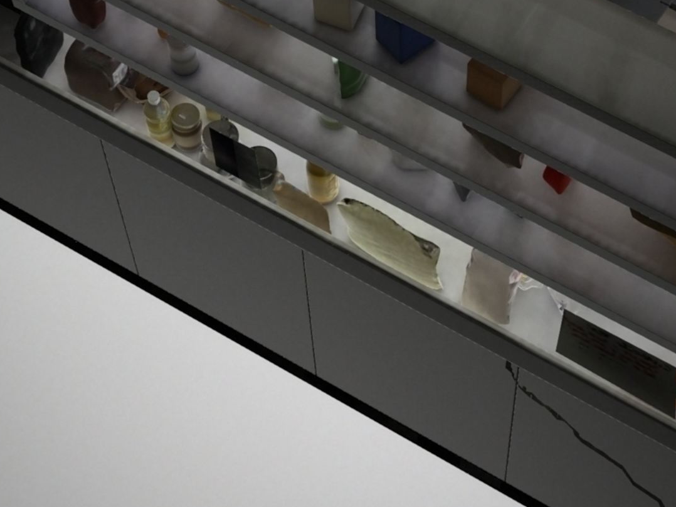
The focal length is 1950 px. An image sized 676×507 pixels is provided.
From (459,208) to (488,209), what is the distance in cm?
6.3

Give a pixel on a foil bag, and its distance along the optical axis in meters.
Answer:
(404, 260), 4.498 meters

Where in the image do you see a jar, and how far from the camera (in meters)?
(183,116), 4.734 meters

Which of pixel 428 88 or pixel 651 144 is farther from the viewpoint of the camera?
pixel 428 88

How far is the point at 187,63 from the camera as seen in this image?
14.106ft

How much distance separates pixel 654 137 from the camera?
3407 millimetres

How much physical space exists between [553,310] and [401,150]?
79.0 cm

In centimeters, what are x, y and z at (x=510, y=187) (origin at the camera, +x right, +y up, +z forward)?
(34.5, 13.1, 391.0)

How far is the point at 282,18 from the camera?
383.1 centimetres

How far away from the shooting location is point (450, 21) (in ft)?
11.583

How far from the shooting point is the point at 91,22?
171.57 inches

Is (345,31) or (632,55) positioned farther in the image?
(345,31)

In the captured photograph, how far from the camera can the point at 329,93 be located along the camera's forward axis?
4.027 m

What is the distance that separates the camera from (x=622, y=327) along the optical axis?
14.966 feet

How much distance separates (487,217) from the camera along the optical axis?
415.2cm

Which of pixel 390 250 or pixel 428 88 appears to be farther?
pixel 390 250

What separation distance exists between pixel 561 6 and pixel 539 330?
3.960ft

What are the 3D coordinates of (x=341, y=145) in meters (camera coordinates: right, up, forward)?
(0.008, 0.234, 4.246)

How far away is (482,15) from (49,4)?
130.3 cm
